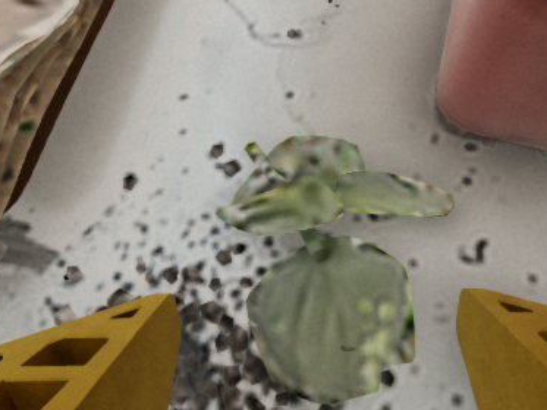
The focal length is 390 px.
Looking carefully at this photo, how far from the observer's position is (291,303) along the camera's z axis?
0.114m

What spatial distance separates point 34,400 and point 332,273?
0.073 meters

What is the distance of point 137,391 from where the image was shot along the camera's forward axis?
0.251 ft

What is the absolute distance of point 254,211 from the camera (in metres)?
0.108

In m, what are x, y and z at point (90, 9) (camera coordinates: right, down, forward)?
(-0.054, -0.059, 0.109)

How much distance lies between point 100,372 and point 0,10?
0.280 feet

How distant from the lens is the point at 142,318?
82mm

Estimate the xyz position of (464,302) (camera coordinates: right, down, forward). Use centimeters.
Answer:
(4.4, 2.1, 9.0)

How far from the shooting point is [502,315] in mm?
75

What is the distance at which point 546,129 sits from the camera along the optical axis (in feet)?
0.325

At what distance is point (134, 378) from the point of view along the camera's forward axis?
0.075 meters

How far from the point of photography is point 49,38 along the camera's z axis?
0.097 metres

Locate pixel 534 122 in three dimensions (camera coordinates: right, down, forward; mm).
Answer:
(69, -22, 97)

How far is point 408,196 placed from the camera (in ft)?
0.374
